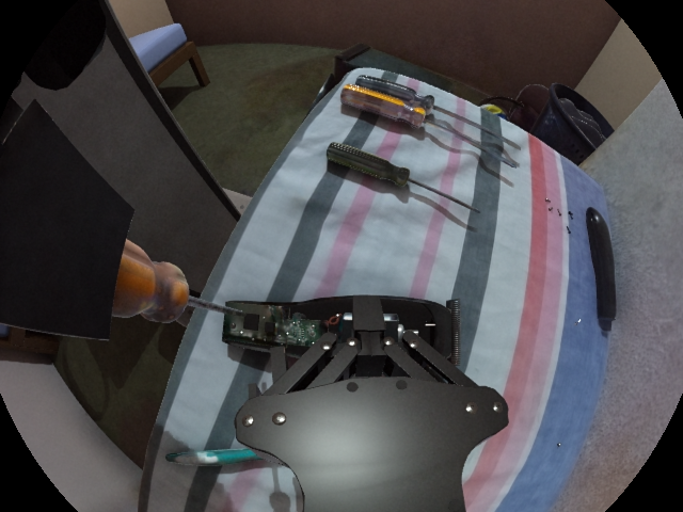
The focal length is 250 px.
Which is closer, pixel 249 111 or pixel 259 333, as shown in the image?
pixel 259 333

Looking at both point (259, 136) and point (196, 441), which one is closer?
point (196, 441)

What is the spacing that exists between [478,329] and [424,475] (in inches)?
5.31

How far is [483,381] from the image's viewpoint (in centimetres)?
14.6

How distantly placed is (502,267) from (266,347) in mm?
183

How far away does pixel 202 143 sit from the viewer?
107.1 cm

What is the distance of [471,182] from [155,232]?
1.341 feet

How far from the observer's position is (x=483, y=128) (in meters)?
0.203

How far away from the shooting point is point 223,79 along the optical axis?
1263mm

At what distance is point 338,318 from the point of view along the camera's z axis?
0.136 metres

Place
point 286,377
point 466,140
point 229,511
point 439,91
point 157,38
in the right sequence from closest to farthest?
1. point 286,377
2. point 229,511
3. point 466,140
4. point 439,91
5. point 157,38

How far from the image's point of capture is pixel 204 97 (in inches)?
47.43

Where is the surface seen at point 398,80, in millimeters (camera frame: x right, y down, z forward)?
(66, -202, 238)

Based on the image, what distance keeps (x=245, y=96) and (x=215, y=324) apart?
1.479 metres

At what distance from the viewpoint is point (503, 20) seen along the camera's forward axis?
0.733 metres

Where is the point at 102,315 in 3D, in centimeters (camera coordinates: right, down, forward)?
(-2.8, 0.7, 2.0)

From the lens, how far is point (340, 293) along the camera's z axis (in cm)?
16.7
